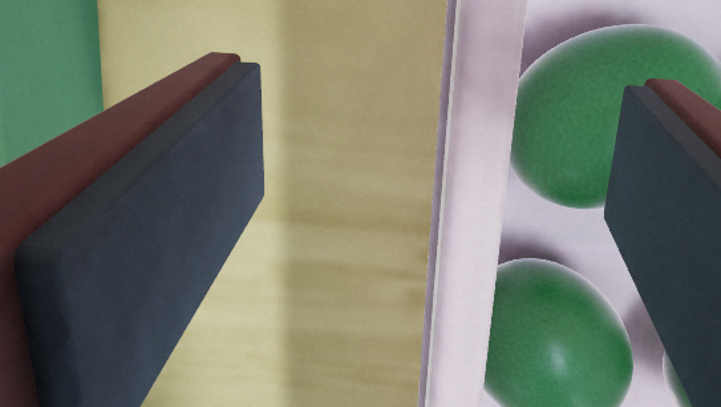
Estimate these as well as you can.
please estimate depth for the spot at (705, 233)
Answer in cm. 6.7 cm
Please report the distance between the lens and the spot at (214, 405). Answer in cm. 32.9 cm
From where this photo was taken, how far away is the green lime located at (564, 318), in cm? 25.2 cm
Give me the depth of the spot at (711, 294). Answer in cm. 6.5 cm
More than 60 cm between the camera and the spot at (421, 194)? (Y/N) N
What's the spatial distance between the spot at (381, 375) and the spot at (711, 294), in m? 0.267 m
